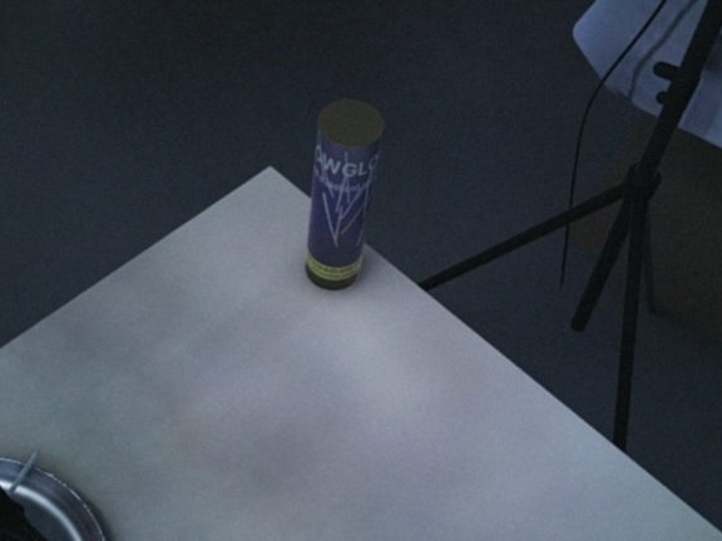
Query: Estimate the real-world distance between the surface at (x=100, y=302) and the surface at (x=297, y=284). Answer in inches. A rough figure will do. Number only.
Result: 8
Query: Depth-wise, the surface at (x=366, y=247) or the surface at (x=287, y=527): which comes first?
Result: surface at (x=287, y=527)
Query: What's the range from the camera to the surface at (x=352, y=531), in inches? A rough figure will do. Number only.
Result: 36
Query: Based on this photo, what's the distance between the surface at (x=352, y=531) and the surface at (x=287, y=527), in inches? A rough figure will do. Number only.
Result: 2
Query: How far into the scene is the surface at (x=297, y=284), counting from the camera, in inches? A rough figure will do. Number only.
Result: 42
